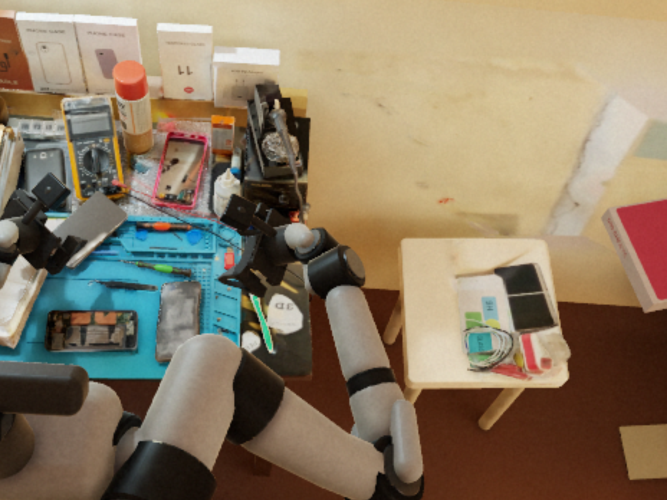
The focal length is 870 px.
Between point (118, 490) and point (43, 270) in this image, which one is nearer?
point (118, 490)

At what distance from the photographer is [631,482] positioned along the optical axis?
220.3 cm

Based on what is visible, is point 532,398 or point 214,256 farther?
point 532,398

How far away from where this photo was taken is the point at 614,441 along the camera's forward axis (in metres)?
2.249

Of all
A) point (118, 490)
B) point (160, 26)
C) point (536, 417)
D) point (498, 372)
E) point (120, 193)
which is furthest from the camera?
point (536, 417)

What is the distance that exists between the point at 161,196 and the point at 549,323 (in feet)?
2.859

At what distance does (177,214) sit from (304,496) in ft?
2.828

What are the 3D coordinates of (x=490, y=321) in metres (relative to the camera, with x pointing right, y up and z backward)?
(0.336, -0.152, -1.867)

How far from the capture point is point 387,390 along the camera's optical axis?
1.081 metres

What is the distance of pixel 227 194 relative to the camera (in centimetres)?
152.0

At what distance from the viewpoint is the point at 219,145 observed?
162.4cm

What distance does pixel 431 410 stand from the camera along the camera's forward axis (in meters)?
2.235

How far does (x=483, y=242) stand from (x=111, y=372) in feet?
3.020

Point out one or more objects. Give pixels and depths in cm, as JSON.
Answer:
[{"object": "open phone", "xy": [79, 338], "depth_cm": 143.4}, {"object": "blue silicone mat", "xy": [66, 298], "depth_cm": 147.0}, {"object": "cream stool", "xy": [429, 263], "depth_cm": 192.8}]

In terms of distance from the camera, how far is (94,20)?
1.440 metres

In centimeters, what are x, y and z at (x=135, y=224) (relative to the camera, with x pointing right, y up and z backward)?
(-35.3, 4.5, -155.4)

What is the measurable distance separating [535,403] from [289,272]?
3.325 ft

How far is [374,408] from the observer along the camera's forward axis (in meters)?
1.069
